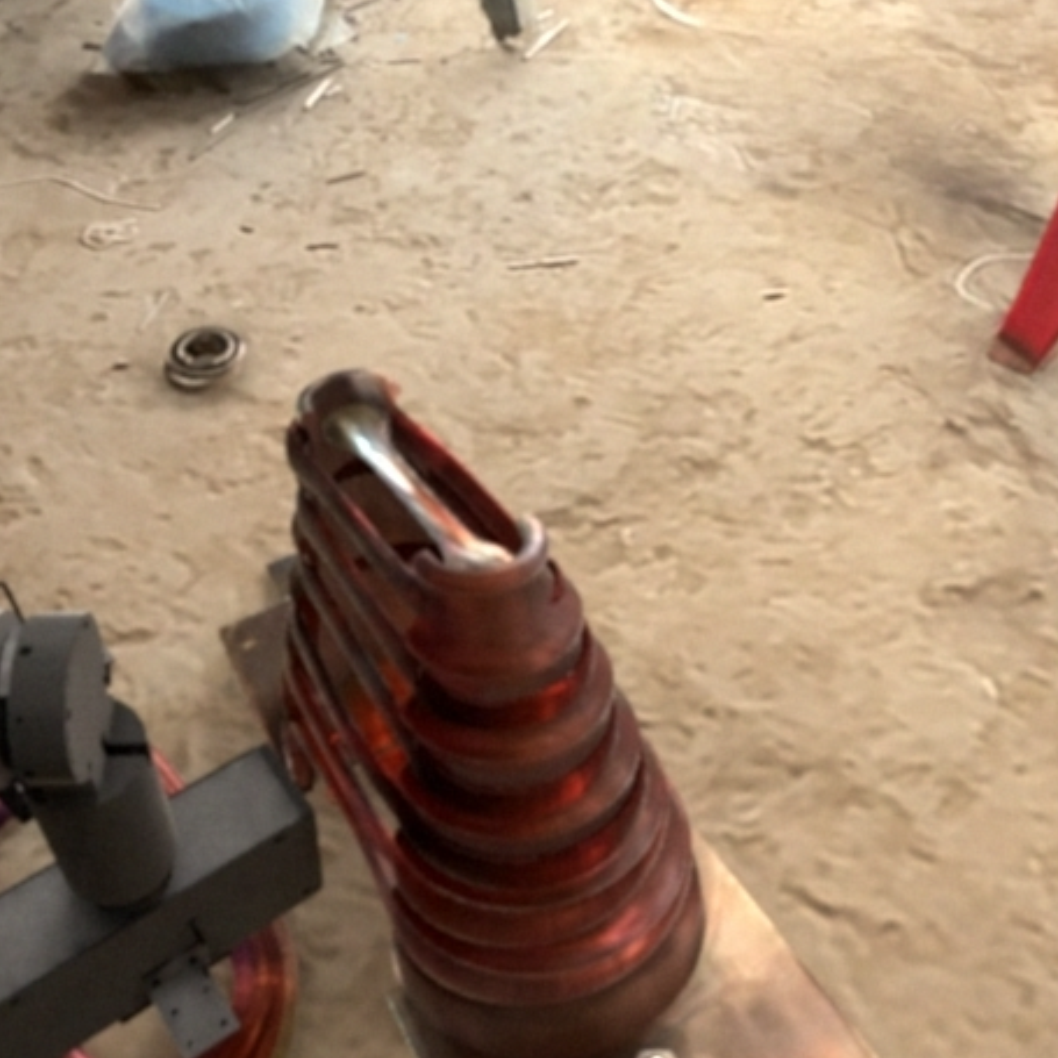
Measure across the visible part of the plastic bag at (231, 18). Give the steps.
True size ≈ 19.6 cm
Endpoints: (113, 18), (317, 18)
Size in the image = 317 - 113 = 204 px
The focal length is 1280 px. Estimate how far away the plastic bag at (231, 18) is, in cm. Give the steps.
Distance = focal length · true size / size in the image = 1280 · 19.6 / 204 = 123.0 cm
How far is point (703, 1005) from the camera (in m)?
0.558
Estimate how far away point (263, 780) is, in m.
0.571
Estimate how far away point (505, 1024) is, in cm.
53.9
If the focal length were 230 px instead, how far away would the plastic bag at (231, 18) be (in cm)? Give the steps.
Distance = focal length · true size / size in the image = 230 · 19.6 / 204 = 22.1 cm
